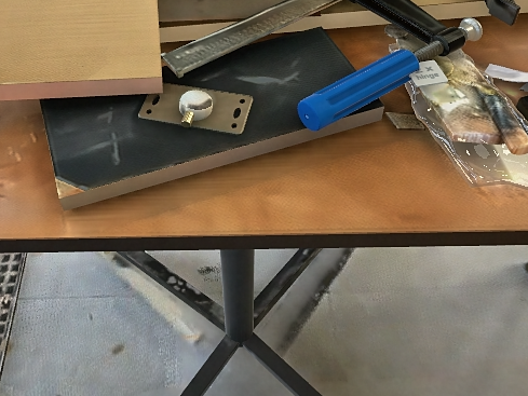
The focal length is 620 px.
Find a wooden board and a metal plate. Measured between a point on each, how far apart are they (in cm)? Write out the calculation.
Wooden board: pixel (114, 10), depth ≈ 51.7 cm
Metal plate: pixel (189, 101), depth ≈ 45.1 cm
Offset in the image plane ≈ 9.9 cm
Depth offset = 51.7 - 45.1 = 6.6 cm
Straight-line distance = √(offset in the image plane² + depth offset²) = √(9.9² + 6.6²) = 11.9 cm
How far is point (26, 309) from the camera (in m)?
1.251
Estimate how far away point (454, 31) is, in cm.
47.3
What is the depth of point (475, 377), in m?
1.092
